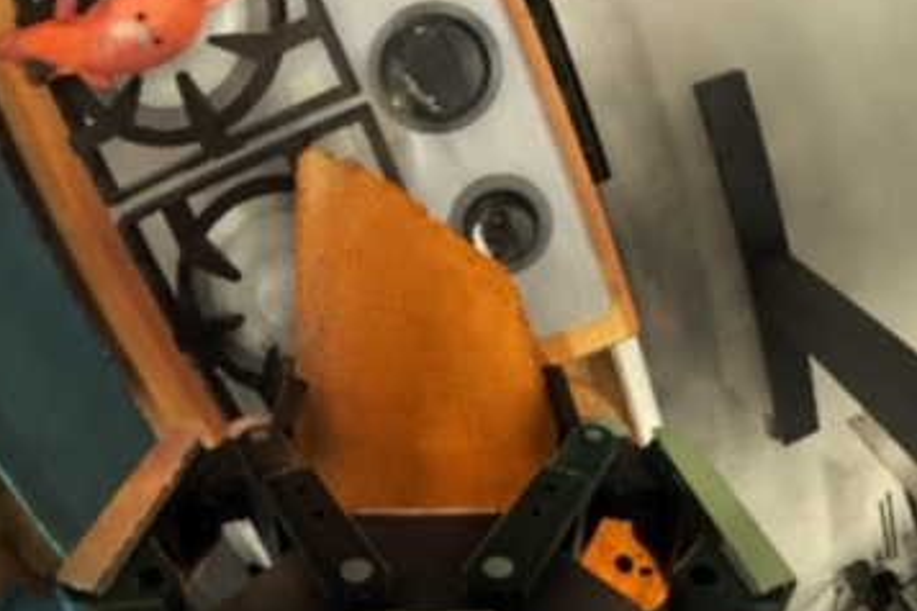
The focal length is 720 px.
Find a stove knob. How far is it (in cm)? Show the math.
Position in the image: (412, 68)
Edges: (378, 68), (490, 68)
Size in the image = 490 - 378 = 112 px
Actual size ≈ 4.9 cm
Distance from the camera = focal length * actual size / size in the image = 720 * 4.9 / 112 = 31.5 cm
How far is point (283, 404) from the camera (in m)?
0.187
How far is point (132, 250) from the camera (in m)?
0.329
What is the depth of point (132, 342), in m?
0.377
